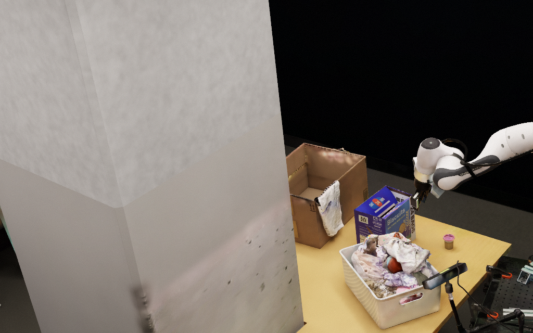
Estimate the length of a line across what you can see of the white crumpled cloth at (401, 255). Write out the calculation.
Actual size ≈ 16.3 cm
Edges: (386, 250), (425, 264)
Apparent size = √((425 − 386)² + (264 − 250)²) = 41 px
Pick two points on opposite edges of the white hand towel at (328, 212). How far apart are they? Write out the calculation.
Actual size ≈ 23.8 cm
Edges: (326, 187), (331, 236)
Apparent size = √((331 − 326)² + (236 − 187)²) = 49 px
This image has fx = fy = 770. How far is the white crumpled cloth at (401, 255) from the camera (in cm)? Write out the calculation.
Depth = focal length × actual size / apparent size = 770 × 16.3 / 41 = 306.1 cm
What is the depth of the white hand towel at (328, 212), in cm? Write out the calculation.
Depth = focal length × actual size / apparent size = 770 × 23.8 / 49 = 374.0 cm
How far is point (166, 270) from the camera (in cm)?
243.2
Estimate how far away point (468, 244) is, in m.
3.469
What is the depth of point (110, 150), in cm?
213.8
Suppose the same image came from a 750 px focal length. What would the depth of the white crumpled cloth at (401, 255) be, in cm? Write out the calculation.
Depth = focal length × actual size / apparent size = 750 × 16.3 / 41 = 298.2 cm
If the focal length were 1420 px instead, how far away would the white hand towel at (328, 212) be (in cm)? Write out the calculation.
Depth = focal length × actual size / apparent size = 1420 × 23.8 / 49 = 689.7 cm
